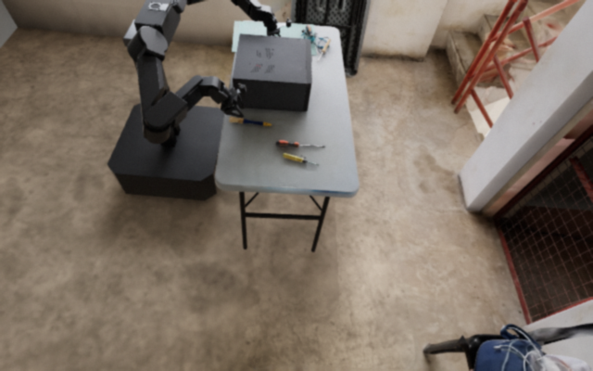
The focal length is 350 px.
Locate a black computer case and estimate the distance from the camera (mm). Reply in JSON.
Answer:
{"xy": [267, 81], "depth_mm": 1578}

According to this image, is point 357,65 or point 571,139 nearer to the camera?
point 571,139

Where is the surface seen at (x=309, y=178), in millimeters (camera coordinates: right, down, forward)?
(53, -30, 1505)

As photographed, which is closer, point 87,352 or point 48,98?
point 87,352

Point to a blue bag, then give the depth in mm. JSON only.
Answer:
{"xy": [510, 362], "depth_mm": 1285}

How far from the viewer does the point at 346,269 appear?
6.701 feet

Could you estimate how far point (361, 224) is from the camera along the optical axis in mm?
2221

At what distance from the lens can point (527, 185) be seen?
79.57 inches

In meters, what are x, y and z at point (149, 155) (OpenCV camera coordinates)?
(-0.867, -0.178, 2.088)

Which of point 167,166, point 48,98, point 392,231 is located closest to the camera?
point 167,166

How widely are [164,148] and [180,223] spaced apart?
46.1 cm

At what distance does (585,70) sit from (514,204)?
86.6 cm

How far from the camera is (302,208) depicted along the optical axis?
2.254 m

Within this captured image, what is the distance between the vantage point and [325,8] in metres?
2.716

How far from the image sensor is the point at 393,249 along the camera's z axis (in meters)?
2.143

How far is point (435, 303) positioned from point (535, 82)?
4.145 ft

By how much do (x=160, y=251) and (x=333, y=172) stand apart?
1.125m

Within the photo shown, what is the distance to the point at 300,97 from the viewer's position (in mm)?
1657

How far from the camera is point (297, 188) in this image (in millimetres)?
1472
